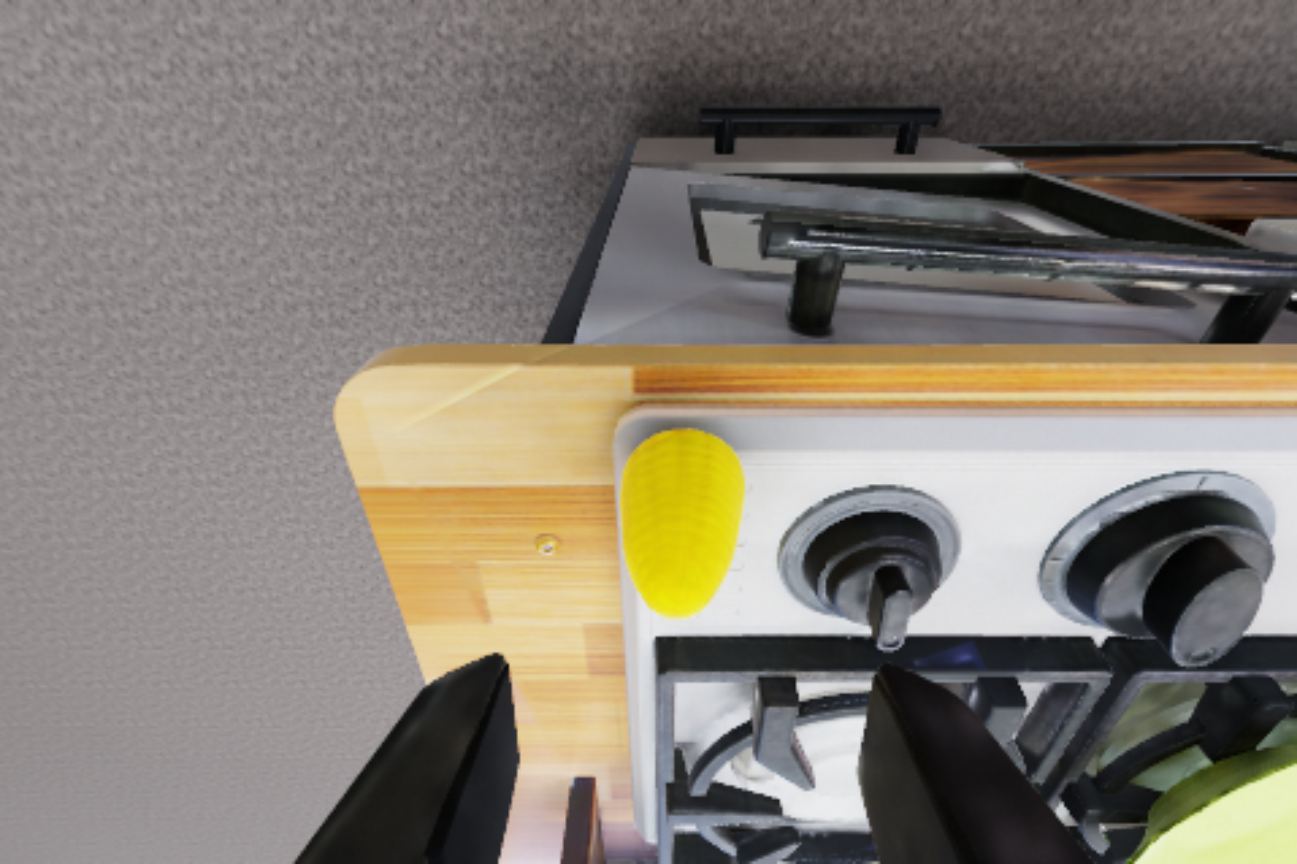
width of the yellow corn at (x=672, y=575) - 1.0 inches
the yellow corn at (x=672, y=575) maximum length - 1.7 inches
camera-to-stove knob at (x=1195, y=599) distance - 5.3 inches
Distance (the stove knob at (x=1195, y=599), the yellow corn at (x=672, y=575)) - 5.0 inches
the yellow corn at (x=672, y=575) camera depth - 4.3 inches
